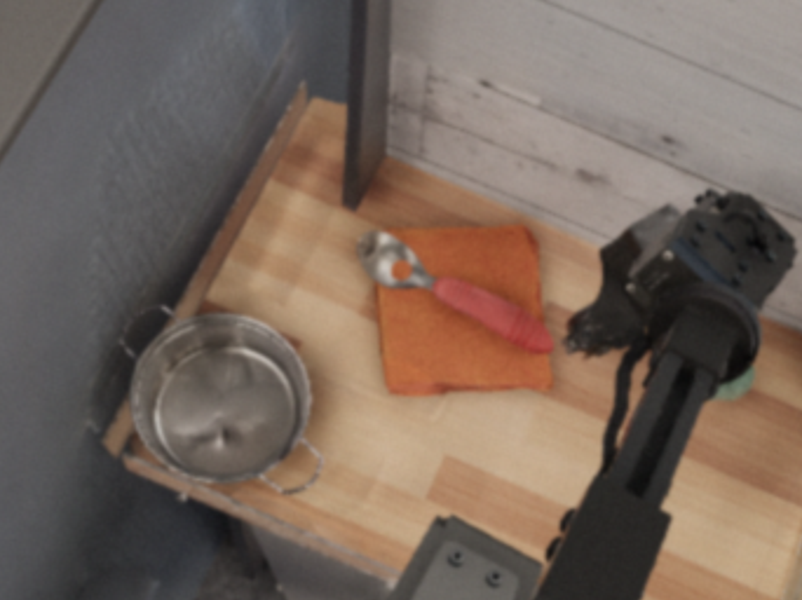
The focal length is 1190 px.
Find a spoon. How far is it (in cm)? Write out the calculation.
Pixel: (510, 317)
Endpoints: (356, 243), (550, 351)
Span in the image = √((550 - 356)² + (351 - 243)²) = 222 px
Actual span ≈ 13.7 cm
Depth = focal length × actual span / span in the image = 1190 × 13.7 / 222 = 73.4 cm
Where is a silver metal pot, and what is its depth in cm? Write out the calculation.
Pixel: (212, 371)
Endpoints: (129, 389), (309, 409)
Span in the image = √((309 - 129)² + (409 - 389)²) = 181 px
Actual span ≈ 10.2 cm
Depth = focal length × actual span / span in the image = 1190 × 10.2 / 181 = 67.1 cm
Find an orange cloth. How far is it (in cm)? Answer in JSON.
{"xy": [416, 355], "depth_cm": 72.9}
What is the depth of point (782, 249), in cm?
51.6
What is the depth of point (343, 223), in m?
0.759
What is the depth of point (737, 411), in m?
0.753
